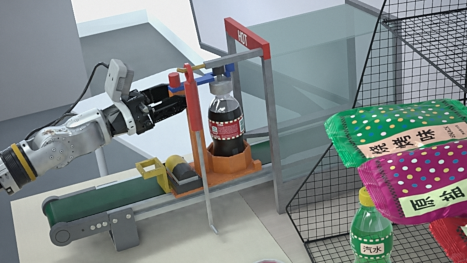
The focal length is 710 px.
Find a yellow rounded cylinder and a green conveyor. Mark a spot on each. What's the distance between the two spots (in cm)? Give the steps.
Yellow rounded cylinder: at (177, 158), depth ≈ 121.5 cm
Green conveyor: at (82, 207), depth ≈ 118.4 cm
Gap across the image ≈ 17.4 cm
Depth gap = 121.5 − 118.4 = 3.1 cm
Distance = √(gap across the image² + depth gap²) = √(17.4² + 3.1²) = 17.7 cm
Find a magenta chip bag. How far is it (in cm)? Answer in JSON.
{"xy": [443, 185], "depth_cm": 80.1}
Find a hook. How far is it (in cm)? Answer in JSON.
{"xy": [197, 126], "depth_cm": 110.3}
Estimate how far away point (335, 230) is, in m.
1.17
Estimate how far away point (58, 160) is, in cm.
107.4
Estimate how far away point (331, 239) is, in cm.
115.2
